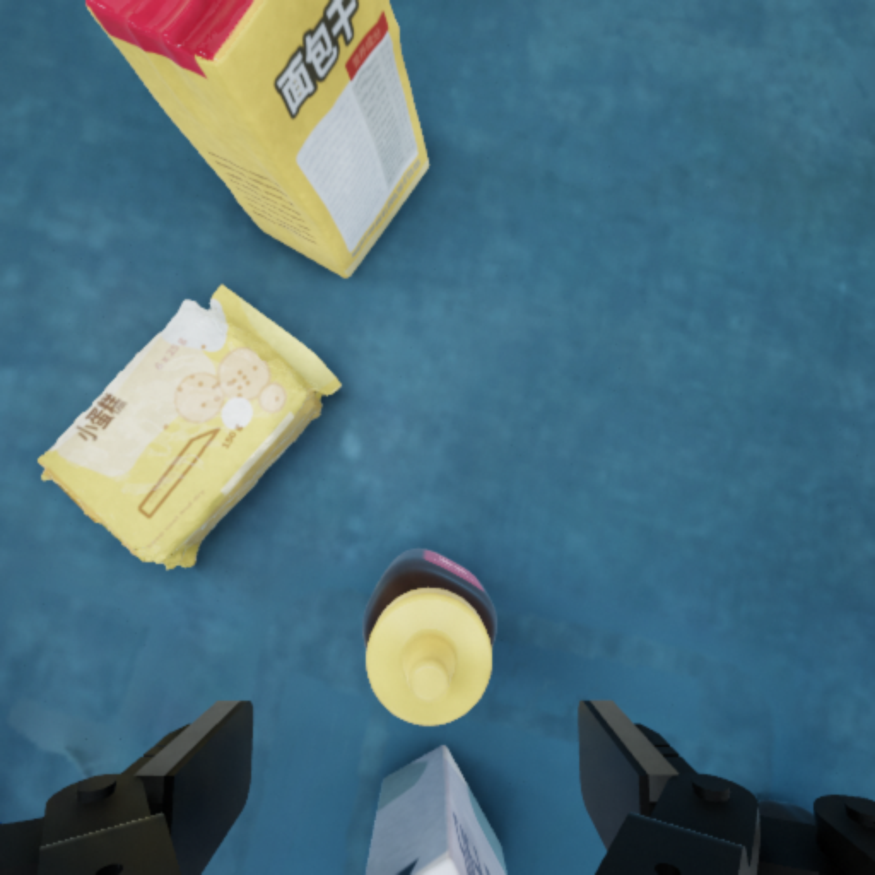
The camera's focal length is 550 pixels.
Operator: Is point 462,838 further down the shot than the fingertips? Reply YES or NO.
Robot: YES.
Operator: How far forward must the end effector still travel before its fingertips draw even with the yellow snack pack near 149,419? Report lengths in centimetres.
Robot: 15.1 cm forward.
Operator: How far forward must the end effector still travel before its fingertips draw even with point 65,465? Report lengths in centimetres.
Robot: 14.9 cm forward.
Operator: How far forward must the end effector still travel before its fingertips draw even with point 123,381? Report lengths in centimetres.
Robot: 15.1 cm forward.
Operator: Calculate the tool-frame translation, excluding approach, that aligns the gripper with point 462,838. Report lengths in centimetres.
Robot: 1.6 cm right, then 8.9 cm down.
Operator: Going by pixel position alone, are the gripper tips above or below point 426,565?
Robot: Below.
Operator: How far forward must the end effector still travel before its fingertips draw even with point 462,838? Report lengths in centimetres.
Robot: 12.3 cm forward.
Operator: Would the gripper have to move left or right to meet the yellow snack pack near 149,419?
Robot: Left.
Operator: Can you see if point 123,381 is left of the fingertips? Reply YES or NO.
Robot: YES.
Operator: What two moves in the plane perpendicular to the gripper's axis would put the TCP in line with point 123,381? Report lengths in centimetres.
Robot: 16.0 cm left, then 11.7 cm up.
